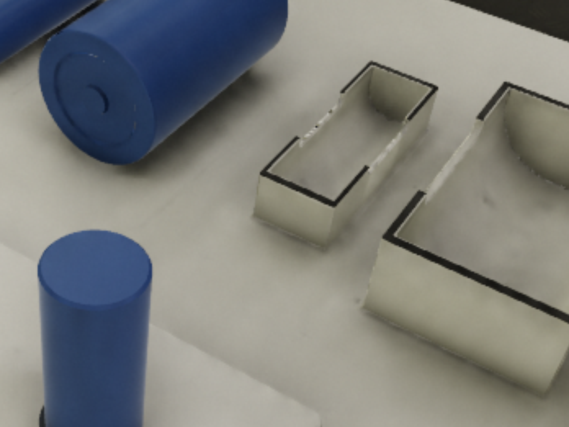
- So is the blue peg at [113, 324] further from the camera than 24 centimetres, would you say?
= no
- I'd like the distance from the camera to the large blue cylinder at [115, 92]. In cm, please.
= 21.9
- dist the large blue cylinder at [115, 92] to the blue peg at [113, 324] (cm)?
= 9.3
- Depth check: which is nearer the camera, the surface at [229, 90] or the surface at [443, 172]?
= surface at [443, 172]
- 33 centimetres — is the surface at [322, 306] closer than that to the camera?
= yes
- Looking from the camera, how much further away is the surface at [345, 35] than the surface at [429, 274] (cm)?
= 9.3
